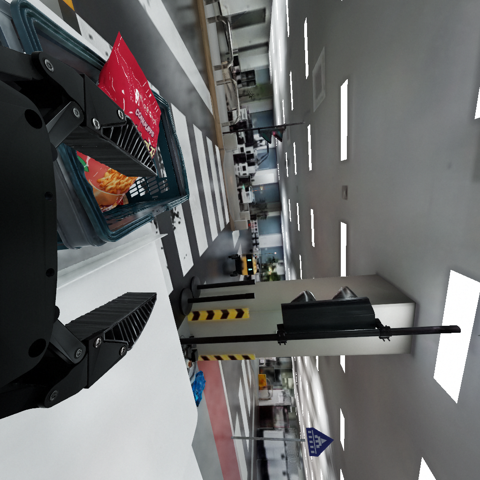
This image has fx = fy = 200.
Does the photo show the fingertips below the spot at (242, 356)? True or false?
false
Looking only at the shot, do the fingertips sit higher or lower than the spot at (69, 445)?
higher
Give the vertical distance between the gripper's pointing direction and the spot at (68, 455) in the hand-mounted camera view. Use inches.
13.4 inches down
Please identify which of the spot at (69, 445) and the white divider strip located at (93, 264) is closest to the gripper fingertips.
the white divider strip located at (93, 264)
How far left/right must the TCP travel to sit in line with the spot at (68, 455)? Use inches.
7.5 inches to the left
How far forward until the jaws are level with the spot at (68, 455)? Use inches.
about 3.9 inches
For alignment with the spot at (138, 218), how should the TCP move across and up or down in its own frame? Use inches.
2.6 inches to the left, then 0.9 inches up
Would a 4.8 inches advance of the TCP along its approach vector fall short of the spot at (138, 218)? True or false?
false
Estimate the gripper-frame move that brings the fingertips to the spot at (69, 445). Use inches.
7.5 inches to the left, then 12.9 inches down, then 4.1 inches forward
